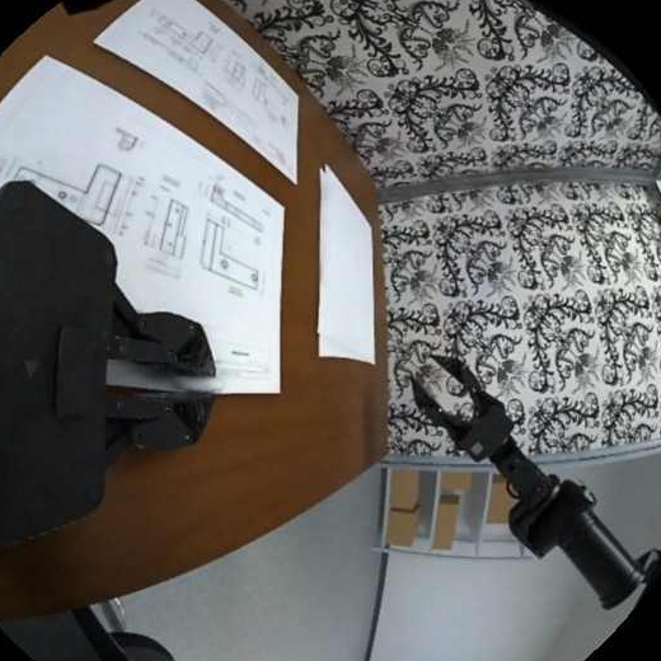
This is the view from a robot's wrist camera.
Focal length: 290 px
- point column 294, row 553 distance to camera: 54.8 inches
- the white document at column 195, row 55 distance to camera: 7.3 inches
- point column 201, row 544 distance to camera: 6.7 inches
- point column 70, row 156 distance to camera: 4.1 inches
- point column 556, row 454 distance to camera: 18.4 inches
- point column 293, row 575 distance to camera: 53.0 inches
